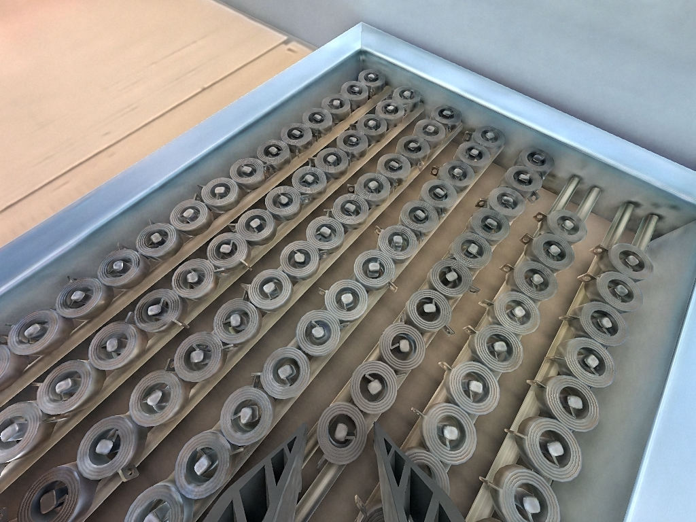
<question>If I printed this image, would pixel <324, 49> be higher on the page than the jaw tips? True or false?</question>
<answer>true</answer>
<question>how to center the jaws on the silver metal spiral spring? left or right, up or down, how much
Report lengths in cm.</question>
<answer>right: 0.6 centimetres, up: 4.9 centimetres</answer>
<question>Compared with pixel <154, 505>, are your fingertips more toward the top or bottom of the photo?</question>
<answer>top</answer>
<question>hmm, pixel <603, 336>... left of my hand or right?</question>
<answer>right</answer>
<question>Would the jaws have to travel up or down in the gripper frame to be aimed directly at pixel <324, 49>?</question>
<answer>up</answer>
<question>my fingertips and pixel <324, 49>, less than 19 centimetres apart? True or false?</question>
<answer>false</answer>
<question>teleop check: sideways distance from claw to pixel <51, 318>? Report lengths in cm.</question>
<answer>left: 13.9 centimetres</answer>
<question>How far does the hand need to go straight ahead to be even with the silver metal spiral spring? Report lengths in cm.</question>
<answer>2.2 centimetres</answer>
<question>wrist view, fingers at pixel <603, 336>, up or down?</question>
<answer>up</answer>
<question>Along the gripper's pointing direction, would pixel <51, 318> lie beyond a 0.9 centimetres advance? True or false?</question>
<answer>true</answer>
